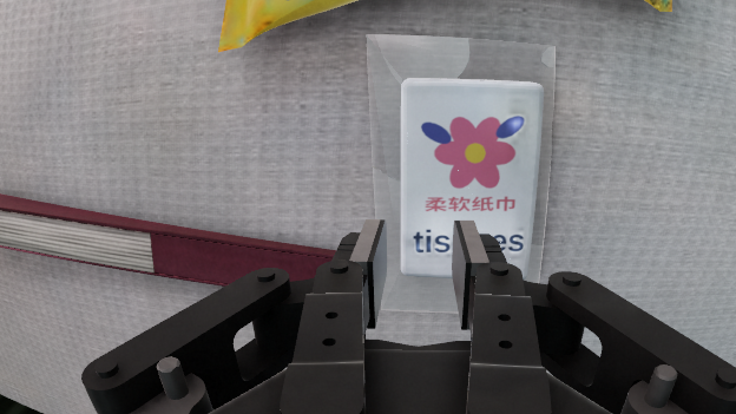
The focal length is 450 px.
Describe the move, relative to the hand, that would put the fingertips at point (560, 8).
a. left by 7.3 centimeters; up by 9.5 centimeters; forward by 9.6 centimeters
b. right by 7.3 centimeters; up by 9.5 centimeters; forward by 9.6 centimeters
c. left by 7.3 centimeters; down by 9.5 centimeters; forward by 9.6 centimeters
d. right by 7.3 centimeters; down by 9.5 centimeters; forward by 9.6 centimeters
Answer: b
find the forward offset of the folding fan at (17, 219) from the fingertips along the gripper's pointing direction
a. 7.3 centimeters
b. 4.8 centimeters
c. 11.2 centimeters
Answer: a
Test item: indicate whether the folding fan is located left or right of the gripper.
a. right
b. left
Answer: b
How far off is point (276, 122) from the fingertips in each gripper direction?
a. left by 7.9 centimeters; down by 3.3 centimeters; forward by 9.5 centimeters
b. right by 7.9 centimeters; up by 3.3 centimeters; forward by 9.5 centimeters
c. right by 7.9 centimeters; down by 3.3 centimeters; forward by 9.5 centimeters
d. left by 7.9 centimeters; up by 3.3 centimeters; forward by 9.5 centimeters
Answer: d
Point (309, 96) — how far ahead of the fingertips along the approach axis?
a. 9.4 centimeters
b. 17.8 centimeters
Answer: a
how to center the jaws on point (309, 96)? left or right, up or down, how much
a. right by 5.9 centimeters; up by 4.6 centimeters
b. right by 5.9 centimeters; down by 4.6 centimeters
c. left by 5.9 centimeters; up by 4.6 centimeters
d. left by 5.9 centimeters; down by 4.6 centimeters
Answer: c
